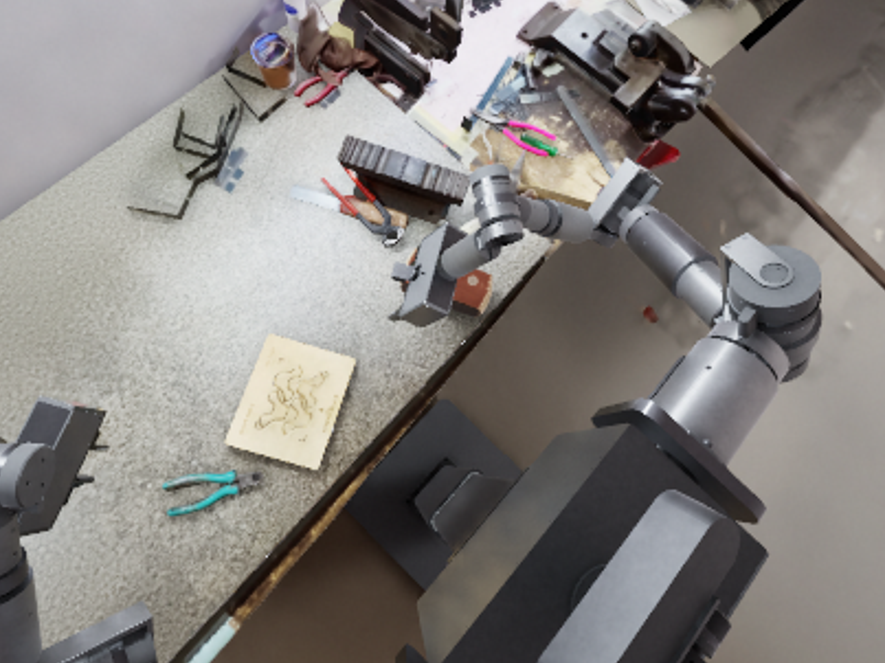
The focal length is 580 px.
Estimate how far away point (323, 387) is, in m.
1.061
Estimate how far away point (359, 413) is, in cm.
107.6
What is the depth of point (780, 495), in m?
2.125
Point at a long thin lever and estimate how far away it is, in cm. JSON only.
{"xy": [736, 130], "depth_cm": 127.5}
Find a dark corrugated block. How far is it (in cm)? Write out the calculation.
Pixel: (438, 185)
Opposite edges: (338, 161), (462, 203)
Size in the image = sqrt((462 - 338)**2 + (203 - 161)**2) = 131 px
True size ~ 25.3 cm
Depth = focal length * true size / size in the image = 580 * 25.3 / 131 = 112.0 cm
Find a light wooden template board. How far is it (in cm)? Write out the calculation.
Pixel: (290, 413)
Opposite edges: (272, 456), (309, 344)
Size in the image = sqrt((309 - 272)**2 + (456 - 344)**2) = 118 px
True size ~ 20.5 cm
Depth = focal length * true size / size in the image = 580 * 20.5 / 118 = 100.8 cm
